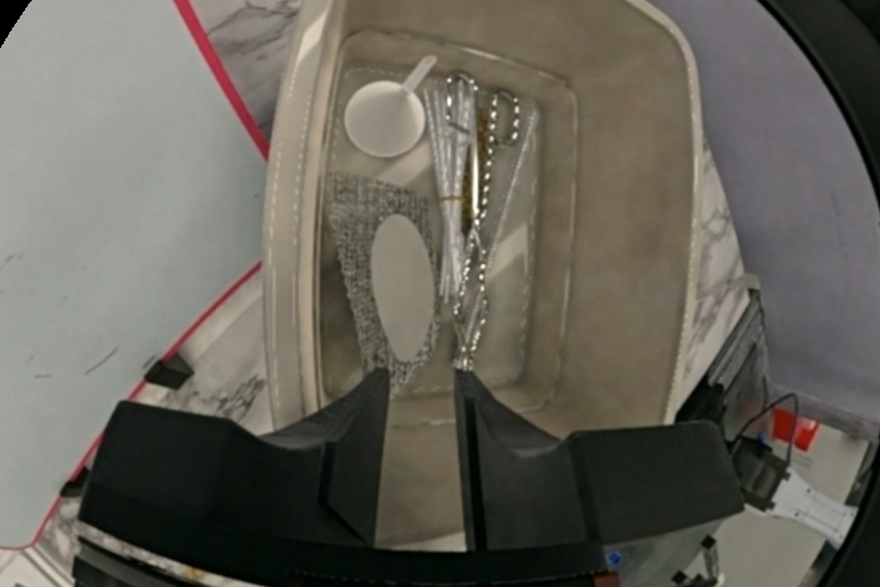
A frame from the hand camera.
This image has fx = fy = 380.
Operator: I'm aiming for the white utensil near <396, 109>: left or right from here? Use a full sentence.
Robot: With respect to the fingers, the white utensil near <396, 109> is located on the left.
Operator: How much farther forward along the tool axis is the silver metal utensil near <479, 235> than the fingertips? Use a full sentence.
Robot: Projected onto the approach axis, the distance from the fingertips to the silver metal utensil near <479, 235> comes to 134 millimeters.
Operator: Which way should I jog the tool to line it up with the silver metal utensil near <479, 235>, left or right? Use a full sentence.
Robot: For alignment with the silver metal utensil near <479, 235>, the direction of travel is right.
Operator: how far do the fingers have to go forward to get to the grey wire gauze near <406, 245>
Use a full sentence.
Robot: Counting only the direction the gripper points, the grey wire gauze near <406, 245> is ahead of the jaw tips by 88 millimeters.
